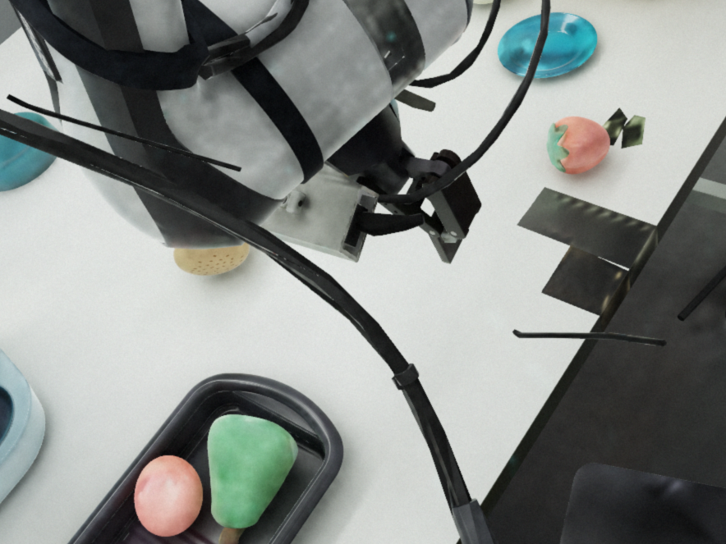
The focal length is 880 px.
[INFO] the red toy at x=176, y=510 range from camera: 637mm
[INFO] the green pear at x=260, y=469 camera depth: 626mm
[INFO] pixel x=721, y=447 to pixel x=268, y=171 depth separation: 1042mm
